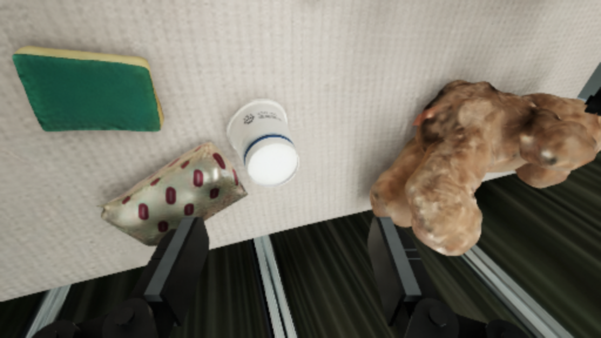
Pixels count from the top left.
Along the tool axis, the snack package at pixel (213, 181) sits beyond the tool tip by 0.147 metres.
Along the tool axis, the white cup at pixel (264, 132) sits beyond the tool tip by 0.147 metres.
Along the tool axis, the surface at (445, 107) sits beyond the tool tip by 0.245 metres.
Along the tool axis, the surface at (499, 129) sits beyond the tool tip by 0.206 metres.
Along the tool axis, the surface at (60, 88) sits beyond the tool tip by 0.134 metres.
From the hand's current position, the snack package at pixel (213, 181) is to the left.
